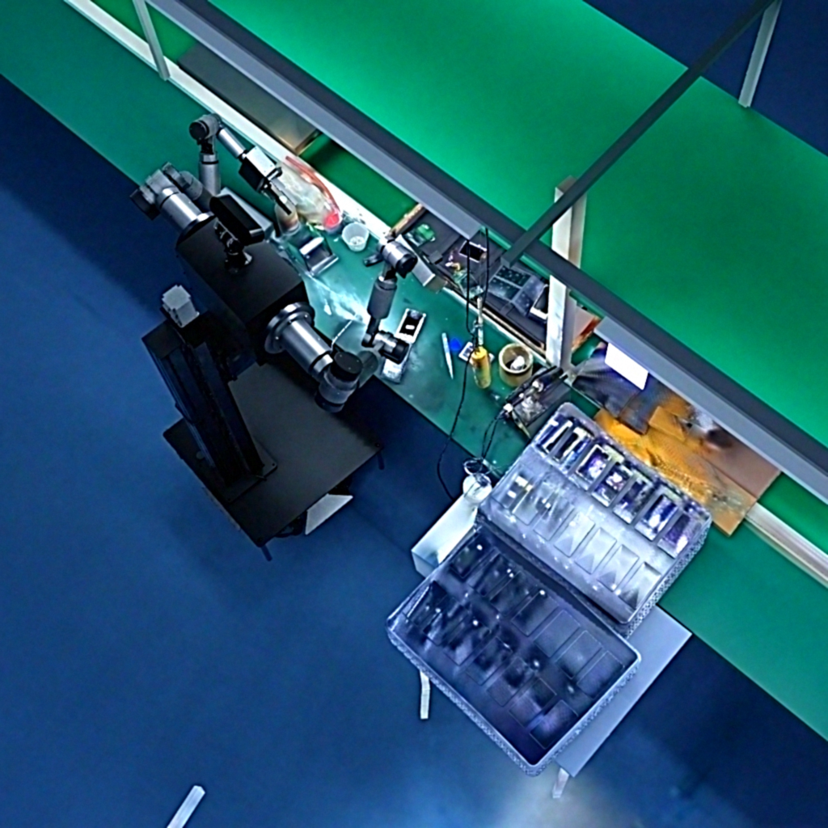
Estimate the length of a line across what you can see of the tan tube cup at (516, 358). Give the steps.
Actual span ≈ 12.2 cm
Endpoints: (516, 342), (516, 386)
Apparent span = 386 - 342 = 44 px
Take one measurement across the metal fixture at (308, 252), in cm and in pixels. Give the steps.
Actual span ≈ 11.0 cm
Endpoints: (297, 262), (325, 239)
Apparent span = √((325 - 297)² + (262 - 239)²) = 36 px
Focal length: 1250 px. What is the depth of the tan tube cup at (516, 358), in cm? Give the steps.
Depth = focal length × actual span / apparent span = 1250 × 12.2 / 44 = 346.6 cm
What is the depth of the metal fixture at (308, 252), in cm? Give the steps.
Depth = focal length × actual span / apparent span = 1250 × 11.0 / 36 = 381.9 cm
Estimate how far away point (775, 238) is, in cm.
309.8
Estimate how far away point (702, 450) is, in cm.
333.1
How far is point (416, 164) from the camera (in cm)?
273.4
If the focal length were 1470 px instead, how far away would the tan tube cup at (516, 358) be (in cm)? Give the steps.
Depth = focal length × actual span / apparent span = 1470 × 12.2 / 44 = 407.6 cm
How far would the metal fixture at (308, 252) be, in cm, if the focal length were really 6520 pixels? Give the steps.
Depth = focal length × actual span / apparent span = 6520 × 11.0 / 36 = 1992.2 cm
